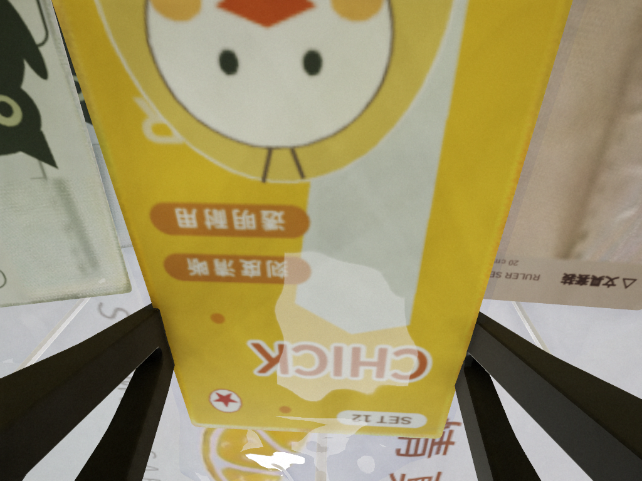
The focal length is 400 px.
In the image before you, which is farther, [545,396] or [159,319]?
[159,319]

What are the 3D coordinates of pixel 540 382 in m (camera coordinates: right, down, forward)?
(0.039, 0.026, 0.071)

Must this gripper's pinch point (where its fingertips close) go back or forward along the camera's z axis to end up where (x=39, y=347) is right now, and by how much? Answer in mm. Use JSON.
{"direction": "forward", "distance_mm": 58}

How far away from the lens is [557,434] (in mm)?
67

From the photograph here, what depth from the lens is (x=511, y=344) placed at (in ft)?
0.273

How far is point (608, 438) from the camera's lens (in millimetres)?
56

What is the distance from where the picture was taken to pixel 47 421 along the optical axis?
0.200 feet

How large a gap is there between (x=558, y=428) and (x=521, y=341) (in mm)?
22

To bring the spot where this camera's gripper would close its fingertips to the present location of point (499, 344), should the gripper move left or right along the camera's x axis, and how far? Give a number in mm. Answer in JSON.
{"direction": "right", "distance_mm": 40}

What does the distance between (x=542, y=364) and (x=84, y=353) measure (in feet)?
0.283

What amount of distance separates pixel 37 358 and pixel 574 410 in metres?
0.197

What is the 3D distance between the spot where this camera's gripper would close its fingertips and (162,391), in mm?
45

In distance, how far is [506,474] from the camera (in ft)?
0.291

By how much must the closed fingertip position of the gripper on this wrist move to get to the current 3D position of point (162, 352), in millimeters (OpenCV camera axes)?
(-39, 7, -13)

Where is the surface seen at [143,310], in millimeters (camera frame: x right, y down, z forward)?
(-44, 17, 97)

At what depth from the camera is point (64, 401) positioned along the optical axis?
0.213 feet

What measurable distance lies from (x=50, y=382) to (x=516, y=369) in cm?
8.4

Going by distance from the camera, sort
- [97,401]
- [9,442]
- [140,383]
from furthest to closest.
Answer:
1. [140,383]
2. [97,401]
3. [9,442]

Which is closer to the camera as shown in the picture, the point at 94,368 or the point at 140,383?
the point at 94,368

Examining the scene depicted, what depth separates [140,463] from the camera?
93mm

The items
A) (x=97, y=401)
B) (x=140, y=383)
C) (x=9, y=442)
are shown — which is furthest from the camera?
(x=140, y=383)

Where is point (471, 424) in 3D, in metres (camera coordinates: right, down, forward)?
(0.038, 0.046, 0.099)

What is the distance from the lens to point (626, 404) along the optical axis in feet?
0.204

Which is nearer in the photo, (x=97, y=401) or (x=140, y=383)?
(x=97, y=401)

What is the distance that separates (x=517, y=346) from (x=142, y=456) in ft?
0.291

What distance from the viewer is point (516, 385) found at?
3.10 inches
